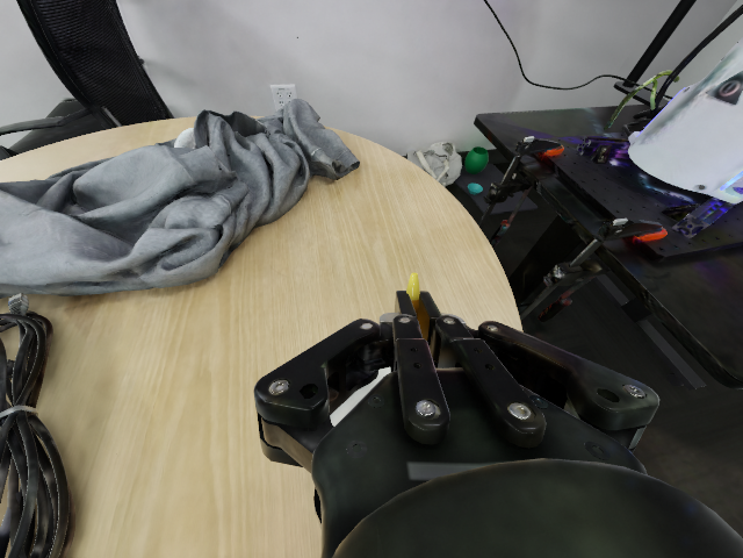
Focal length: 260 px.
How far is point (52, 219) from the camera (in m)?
0.294
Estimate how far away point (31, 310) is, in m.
0.312
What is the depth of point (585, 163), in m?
0.470
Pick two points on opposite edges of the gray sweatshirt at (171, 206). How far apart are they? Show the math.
Physical size ≈ 19.2 cm
Edge pixels: (149, 145), (198, 281)
Size in the image = √((198 - 149)² + (281 - 145)²) = 145 px
